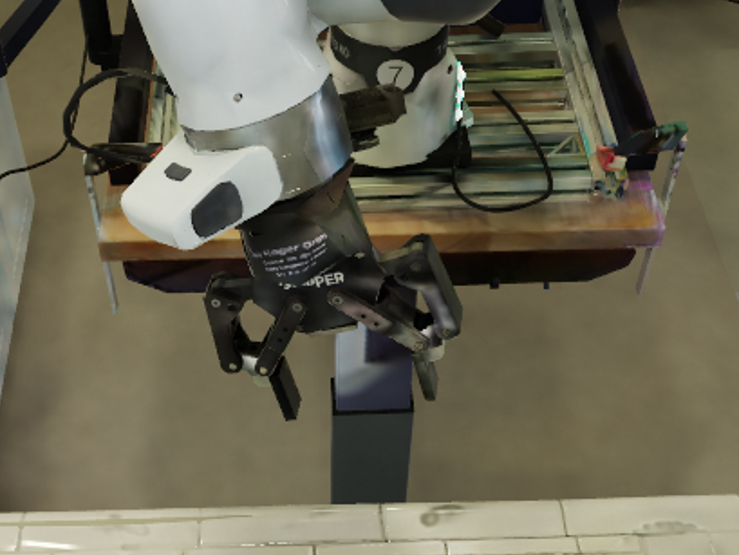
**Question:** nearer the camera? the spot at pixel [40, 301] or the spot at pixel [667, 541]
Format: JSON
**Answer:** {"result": "spot at pixel [667, 541]"}

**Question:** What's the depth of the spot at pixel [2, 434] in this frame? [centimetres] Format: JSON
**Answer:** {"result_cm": 220}

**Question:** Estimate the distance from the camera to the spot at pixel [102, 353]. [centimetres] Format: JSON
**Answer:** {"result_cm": 234}

